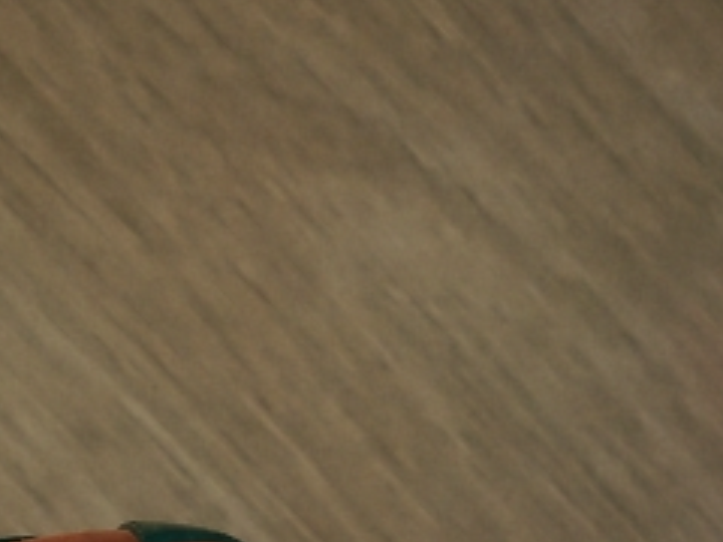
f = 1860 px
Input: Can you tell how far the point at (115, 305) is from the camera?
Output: Roughly 0.223 m
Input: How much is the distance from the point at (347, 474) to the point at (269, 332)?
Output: Roughly 0.021 m
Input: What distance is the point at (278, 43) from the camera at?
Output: Roughly 0.216 m
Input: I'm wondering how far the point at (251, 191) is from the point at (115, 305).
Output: Roughly 0.022 m
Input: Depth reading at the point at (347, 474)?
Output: Roughly 0.230 m
